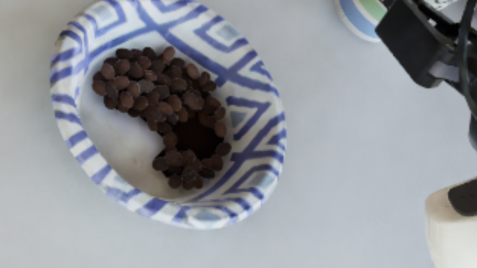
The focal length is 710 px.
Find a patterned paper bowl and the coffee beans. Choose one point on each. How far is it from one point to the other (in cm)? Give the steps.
Patterned paper bowl: pixel (249, 116), depth ~ 45.1 cm
Coffee beans: pixel (153, 61), depth ~ 45.6 cm
Difference in the image plane ~ 7.0 cm
Depth difference = 45.6 - 45.1 = 0.5 cm
Total distance = sqrt(difference in the image plane**2 + depth difference**2) = sqrt(7.0**2 + 0.5**2) = 7.0 cm
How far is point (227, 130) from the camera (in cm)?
45.7
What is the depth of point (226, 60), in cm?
46.0
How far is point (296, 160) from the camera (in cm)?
48.3
